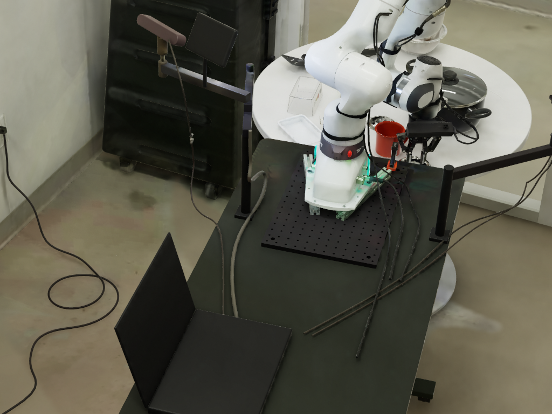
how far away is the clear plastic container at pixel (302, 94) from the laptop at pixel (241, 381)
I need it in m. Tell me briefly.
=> Best guess: 1.37 m.
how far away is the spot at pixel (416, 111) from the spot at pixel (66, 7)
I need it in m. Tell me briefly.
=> Best guess: 1.62 m.
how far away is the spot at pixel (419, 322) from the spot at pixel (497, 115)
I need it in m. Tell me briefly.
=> Best guess: 1.19 m.
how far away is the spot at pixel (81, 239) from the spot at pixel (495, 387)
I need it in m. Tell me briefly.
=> Best guess: 1.62 m.
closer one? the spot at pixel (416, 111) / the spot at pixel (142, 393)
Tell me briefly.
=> The spot at pixel (142, 393), by the look of it.
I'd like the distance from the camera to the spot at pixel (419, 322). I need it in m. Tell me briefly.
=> Somewhere near 2.86 m.
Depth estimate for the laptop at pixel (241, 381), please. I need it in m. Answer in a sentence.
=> The depth is 2.65 m.
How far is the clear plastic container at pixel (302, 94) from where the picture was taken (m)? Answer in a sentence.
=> The depth is 3.78 m.
